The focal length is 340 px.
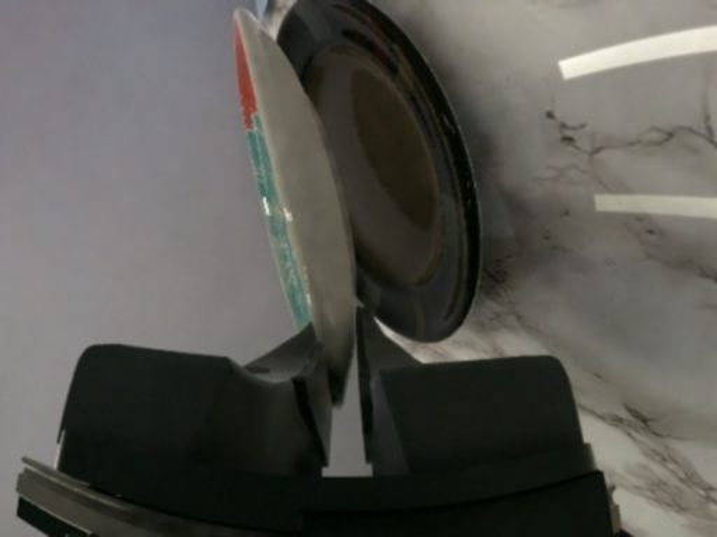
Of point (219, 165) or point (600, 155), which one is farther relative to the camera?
point (219, 165)

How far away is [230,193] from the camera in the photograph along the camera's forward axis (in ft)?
1.085

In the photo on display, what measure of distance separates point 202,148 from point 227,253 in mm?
115

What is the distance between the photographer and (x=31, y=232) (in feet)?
0.811

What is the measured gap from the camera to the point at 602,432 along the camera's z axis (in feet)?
0.388

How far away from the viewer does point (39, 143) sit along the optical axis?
0.234 meters

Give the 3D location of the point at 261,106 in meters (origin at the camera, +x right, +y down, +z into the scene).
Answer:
(-0.025, -0.041, 0.077)

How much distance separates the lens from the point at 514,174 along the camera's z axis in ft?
0.387

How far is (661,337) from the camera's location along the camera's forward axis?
0.265ft

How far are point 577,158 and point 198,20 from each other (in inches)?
15.61

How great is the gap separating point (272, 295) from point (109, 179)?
223 mm

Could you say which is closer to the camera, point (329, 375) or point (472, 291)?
point (329, 375)

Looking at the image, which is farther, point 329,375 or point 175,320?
point 175,320

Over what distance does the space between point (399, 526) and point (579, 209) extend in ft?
0.369

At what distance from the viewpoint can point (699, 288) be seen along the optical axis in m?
0.064

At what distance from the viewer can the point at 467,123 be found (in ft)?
0.418

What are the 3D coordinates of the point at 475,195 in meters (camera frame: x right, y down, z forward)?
(0.038, -0.024, 0.105)
